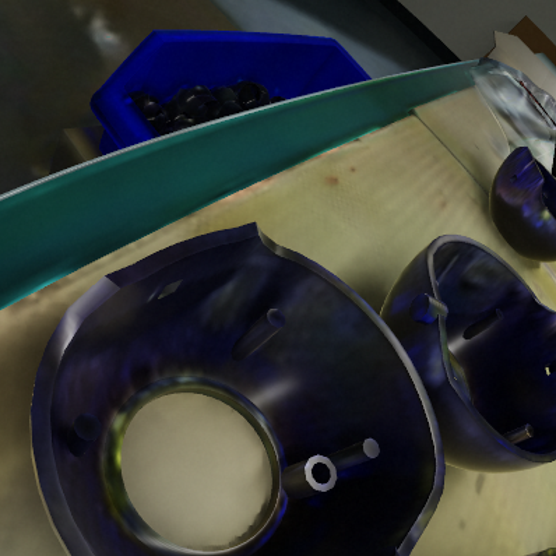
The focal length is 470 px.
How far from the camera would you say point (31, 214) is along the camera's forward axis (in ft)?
0.324

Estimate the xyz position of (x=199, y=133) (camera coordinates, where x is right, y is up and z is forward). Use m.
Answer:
(-0.026, 0.046, 0.145)

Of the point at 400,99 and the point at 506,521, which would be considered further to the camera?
the point at 400,99

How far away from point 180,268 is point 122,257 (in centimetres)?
4.4

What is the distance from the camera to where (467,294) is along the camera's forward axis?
0.465ft

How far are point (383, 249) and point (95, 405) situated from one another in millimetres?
113

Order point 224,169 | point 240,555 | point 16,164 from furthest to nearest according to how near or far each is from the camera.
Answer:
point 16,164 > point 224,169 > point 240,555

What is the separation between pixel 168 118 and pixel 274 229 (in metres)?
0.496

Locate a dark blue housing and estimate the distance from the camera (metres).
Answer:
(334,527), 0.082 metres

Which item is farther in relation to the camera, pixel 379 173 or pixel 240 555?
pixel 379 173

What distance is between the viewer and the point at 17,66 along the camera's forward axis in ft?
3.438

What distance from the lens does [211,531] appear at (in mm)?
81

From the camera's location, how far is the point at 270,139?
0.541ft

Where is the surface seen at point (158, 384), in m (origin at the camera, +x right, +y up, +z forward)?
(-0.023, -0.021, 0.089)

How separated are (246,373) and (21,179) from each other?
1.005 metres

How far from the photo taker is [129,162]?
0.123 meters

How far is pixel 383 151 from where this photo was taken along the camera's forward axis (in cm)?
20.2

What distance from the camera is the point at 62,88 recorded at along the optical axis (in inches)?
43.30
